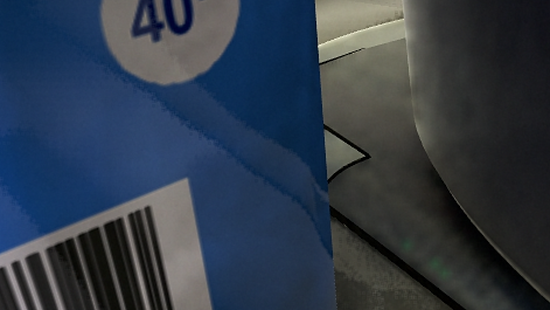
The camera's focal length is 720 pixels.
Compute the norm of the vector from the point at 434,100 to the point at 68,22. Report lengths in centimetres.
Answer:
Around 6.7cm
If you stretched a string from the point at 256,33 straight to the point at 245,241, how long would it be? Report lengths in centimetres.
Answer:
Around 2.7cm
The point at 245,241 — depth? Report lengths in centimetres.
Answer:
Around 9.1cm
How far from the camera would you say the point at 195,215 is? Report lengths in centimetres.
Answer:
Around 8.4cm
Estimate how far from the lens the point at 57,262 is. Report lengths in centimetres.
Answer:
Around 7.6cm
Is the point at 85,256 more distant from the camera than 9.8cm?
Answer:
No
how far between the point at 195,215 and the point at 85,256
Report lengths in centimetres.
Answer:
Around 1.3cm
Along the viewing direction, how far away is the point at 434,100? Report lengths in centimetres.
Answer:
Around 11.6cm
